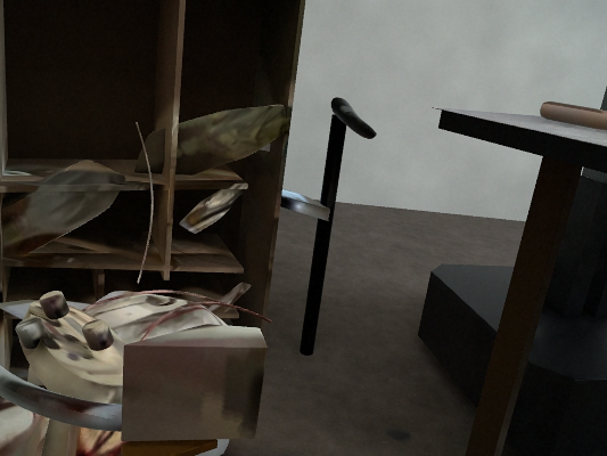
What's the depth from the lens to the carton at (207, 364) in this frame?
0.49m
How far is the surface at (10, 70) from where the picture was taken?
1.24m
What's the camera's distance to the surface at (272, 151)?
1.35m
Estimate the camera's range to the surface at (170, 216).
1.24m
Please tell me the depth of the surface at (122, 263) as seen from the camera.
1.23m
